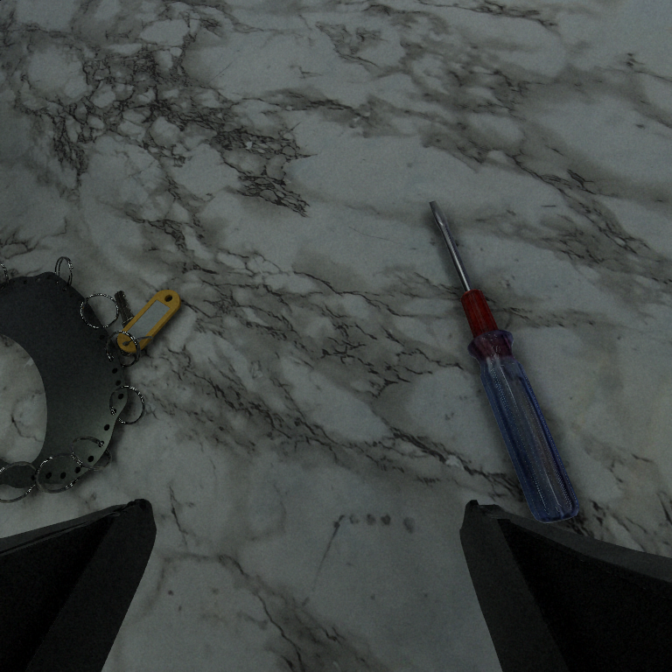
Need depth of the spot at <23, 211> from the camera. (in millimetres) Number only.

369

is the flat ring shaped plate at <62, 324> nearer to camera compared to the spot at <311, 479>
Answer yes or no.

no

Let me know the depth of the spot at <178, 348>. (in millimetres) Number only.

286

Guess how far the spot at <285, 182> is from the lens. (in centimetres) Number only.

33.2

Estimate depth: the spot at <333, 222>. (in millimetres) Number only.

308

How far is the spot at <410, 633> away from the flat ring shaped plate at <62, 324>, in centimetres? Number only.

28.1

